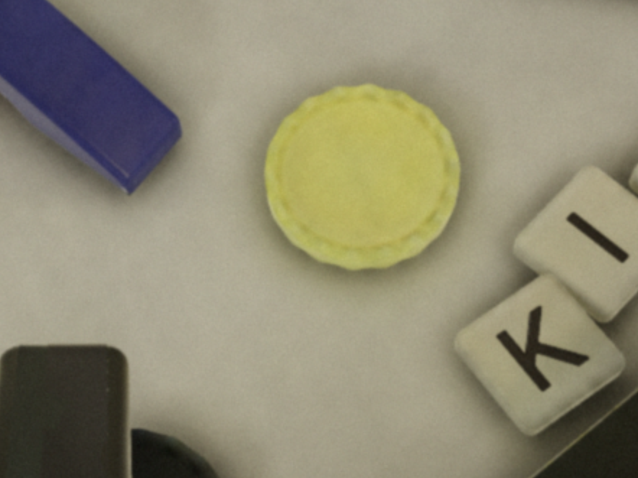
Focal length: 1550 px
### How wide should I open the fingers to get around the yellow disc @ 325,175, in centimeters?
Close to 3.2 centimeters.

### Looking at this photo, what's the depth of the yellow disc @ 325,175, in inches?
It's roughly 10.2 inches from the lens.

